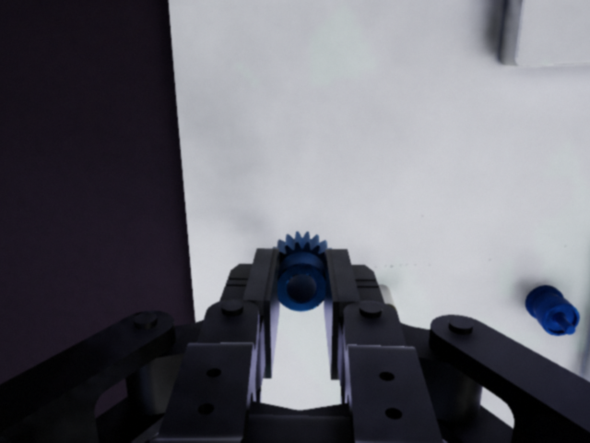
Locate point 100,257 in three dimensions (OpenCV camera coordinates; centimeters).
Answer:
(-8.1, 1.5, 21.0)

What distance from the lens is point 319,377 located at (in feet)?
0.716

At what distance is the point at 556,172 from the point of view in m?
0.187

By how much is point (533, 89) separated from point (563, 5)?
2.9 centimetres

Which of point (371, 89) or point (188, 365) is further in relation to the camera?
point (371, 89)

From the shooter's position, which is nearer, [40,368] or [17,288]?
[40,368]

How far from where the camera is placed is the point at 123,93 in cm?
18.8

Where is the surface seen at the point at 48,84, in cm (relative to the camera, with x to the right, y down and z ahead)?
(-9.2, -5.1, 18.7)

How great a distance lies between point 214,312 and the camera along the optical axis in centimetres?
11.4

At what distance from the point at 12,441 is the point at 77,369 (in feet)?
0.053

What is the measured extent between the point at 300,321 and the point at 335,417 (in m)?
0.127

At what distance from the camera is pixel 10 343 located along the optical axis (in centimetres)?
22.4

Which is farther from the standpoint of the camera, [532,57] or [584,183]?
[584,183]

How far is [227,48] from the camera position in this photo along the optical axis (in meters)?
0.176

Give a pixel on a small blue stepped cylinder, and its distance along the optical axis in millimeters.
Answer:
[547,313], 189 millimeters

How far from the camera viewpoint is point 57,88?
187mm

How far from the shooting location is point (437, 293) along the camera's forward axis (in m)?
0.204
